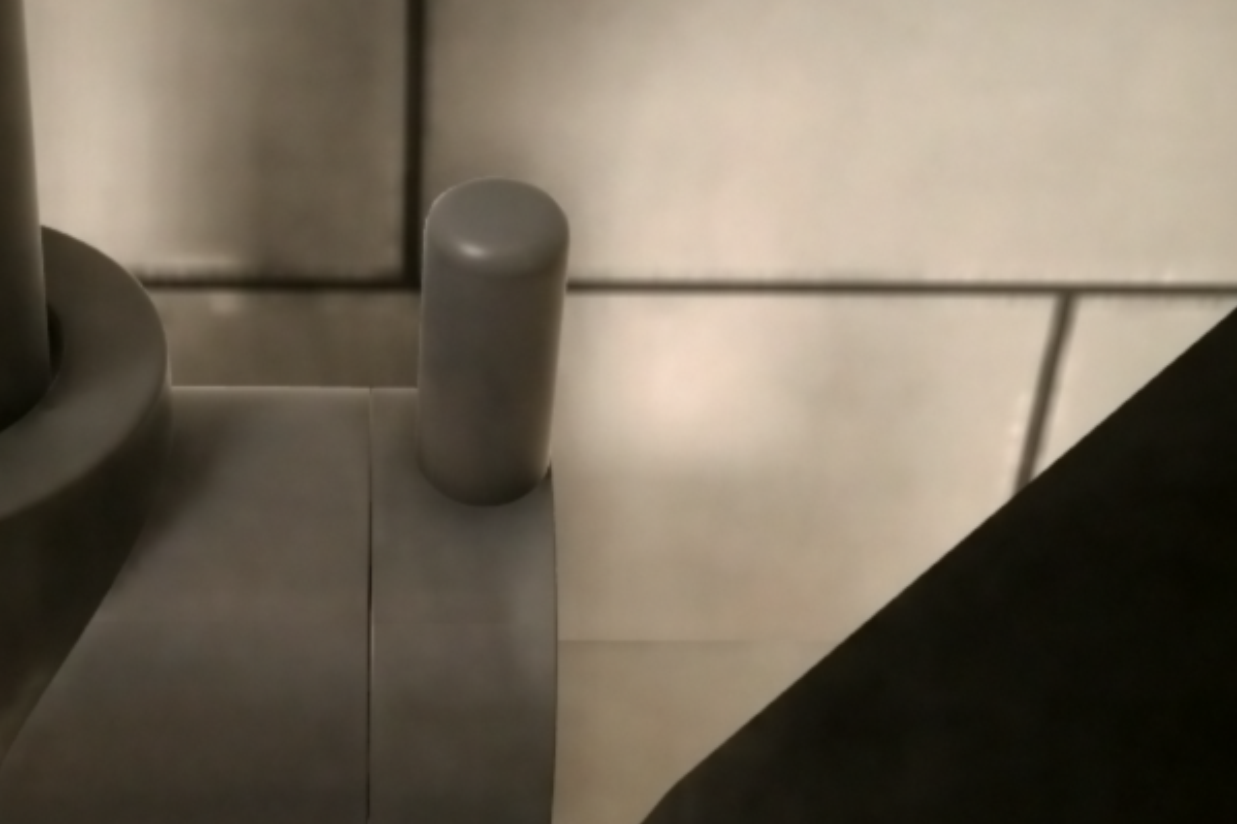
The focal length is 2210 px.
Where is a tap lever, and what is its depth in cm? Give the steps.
Position in the image: (432, 738)
Opposite edges: (370, 531), (555, 537)
Apparent size = √((555 − 370)² + (537 − 531)²) = 185 px
Physical size ≈ 1.1 cm
Depth = focal length × physical size / apparent size = 2210 × 1.1 / 185 = 13.1 cm
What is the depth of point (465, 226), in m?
0.12
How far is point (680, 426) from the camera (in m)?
0.17
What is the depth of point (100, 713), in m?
0.13
